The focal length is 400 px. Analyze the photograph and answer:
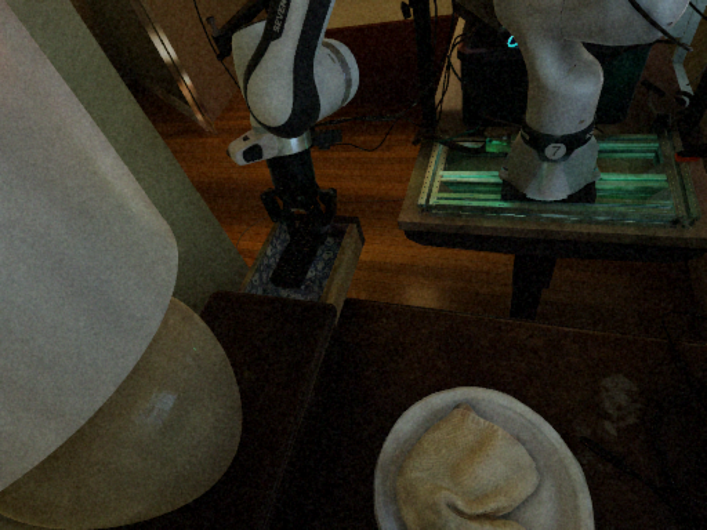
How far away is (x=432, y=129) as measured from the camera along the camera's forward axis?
1.050 m

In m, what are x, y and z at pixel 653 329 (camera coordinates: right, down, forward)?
(1.091, 0.233, 1.443)

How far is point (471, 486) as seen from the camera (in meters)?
0.482

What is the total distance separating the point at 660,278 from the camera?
1558 millimetres

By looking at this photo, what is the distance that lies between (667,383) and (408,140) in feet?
7.025

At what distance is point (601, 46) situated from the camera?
814 millimetres

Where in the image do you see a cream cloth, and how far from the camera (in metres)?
(483,481), 0.487 metres

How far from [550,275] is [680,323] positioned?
2.942 feet

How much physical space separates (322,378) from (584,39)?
62.3cm

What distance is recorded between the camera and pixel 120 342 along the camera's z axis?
0.243 metres

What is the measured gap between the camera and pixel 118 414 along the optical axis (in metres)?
0.316

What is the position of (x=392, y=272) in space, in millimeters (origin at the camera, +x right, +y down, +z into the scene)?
(184, 36, 1862)

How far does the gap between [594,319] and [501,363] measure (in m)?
1.121

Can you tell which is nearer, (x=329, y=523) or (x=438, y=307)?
(x=329, y=523)

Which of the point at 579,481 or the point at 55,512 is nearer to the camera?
the point at 55,512

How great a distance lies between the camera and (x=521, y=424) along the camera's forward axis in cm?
53.7

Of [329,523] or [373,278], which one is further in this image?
[373,278]

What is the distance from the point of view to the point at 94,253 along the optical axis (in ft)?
0.734
